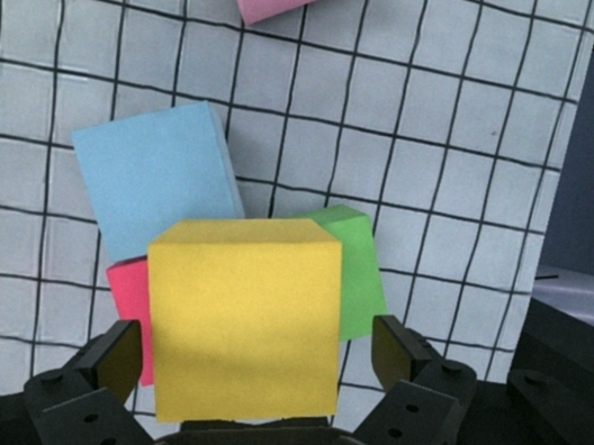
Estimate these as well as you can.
### Compared with the light blue cube at pixel (131, 155), is the yellow cube at pixel (219, 342) farther from the camera? Return a boolean.
false

### Check the photo: how much farther is the spot at pixel (358, 138) than the spot at pixel (378, 319)? No need to be exact.
How much farther the spot at pixel (358, 138) is than the spot at pixel (378, 319) from the camera: 0.14 m.

### From this vantage point, how far off is the spot at pixel (84, 58)? No need to be exact.
The distance from the camera to the spot at pixel (84, 58) is 0.25 m.

### Tell me the distance from the viewpoint to the spot at pixel (16, 130). No need to be exact.
The spot at pixel (16, 130) sits 0.25 m from the camera.

### How far does the camera sit from the spot at pixel (561, 120)? No need to be exact.
From the viewpoint of this photo, the spot at pixel (561, 120) is 0.29 m away.

